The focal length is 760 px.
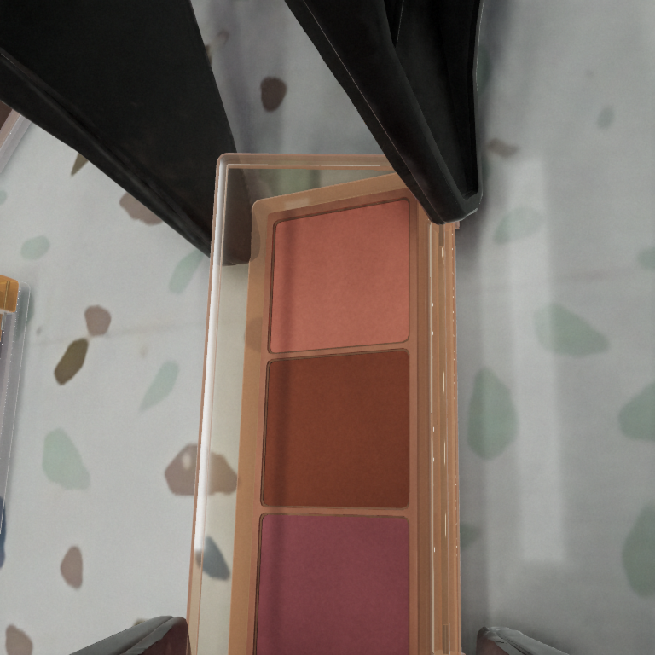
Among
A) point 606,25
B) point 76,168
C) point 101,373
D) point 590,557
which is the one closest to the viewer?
point 590,557

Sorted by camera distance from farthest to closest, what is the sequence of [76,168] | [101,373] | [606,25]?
[76,168], [101,373], [606,25]

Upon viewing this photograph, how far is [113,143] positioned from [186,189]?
0.019 m

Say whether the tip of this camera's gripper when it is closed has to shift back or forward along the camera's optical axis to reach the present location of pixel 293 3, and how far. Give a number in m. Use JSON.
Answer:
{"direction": "back", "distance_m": 0.020}

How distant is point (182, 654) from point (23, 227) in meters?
0.140

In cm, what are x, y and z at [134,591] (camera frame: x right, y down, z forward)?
(-4.4, 6.0, 17.2)

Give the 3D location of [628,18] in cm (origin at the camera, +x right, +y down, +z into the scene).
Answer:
(5.9, -6.0, 14.8)

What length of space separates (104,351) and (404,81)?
0.369ft

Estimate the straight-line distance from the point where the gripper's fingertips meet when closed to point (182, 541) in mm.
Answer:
53

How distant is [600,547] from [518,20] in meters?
0.106

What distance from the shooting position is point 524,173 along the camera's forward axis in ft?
0.495

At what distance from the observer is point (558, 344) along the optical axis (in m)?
0.140

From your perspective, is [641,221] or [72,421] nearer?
[641,221]

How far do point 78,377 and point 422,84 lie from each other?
11.7 centimetres

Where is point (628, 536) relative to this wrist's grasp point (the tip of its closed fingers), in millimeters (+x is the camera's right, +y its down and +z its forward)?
(51, -13, 1)

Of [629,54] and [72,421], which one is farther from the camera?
[72,421]

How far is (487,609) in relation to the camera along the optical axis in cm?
13.5

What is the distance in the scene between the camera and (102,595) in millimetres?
176

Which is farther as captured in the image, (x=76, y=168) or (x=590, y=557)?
(x=76, y=168)

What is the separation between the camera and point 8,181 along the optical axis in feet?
0.745

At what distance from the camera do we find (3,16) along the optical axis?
0.127m

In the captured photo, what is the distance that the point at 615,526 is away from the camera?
0.422ft

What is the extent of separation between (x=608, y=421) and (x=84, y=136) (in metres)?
0.108

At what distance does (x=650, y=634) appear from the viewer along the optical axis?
0.403ft

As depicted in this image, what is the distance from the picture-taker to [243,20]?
19.6 cm

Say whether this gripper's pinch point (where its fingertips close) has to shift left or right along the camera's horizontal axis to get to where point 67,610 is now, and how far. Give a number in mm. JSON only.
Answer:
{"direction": "left", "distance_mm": 61}

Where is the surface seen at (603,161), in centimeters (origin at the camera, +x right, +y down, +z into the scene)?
(5.2, -3.1, 14.4)
